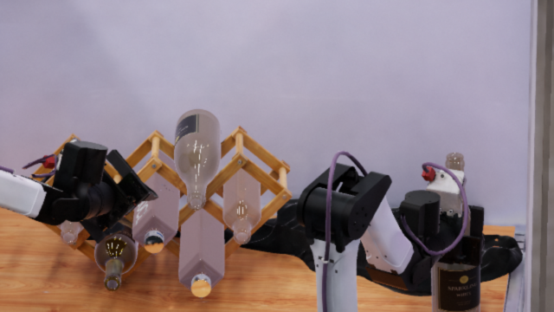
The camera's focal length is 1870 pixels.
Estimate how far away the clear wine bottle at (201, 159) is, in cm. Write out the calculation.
Actual span ≈ 8.2 cm
Edge pixels: (174, 159), (220, 159)
Span in the image = 220 - 174 = 46 px
Distance = focal length · actual span / span in the image = 1870 · 8.2 / 46 = 333.3 cm
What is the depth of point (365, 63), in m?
3.479
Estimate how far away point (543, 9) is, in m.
2.272
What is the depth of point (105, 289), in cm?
336.4
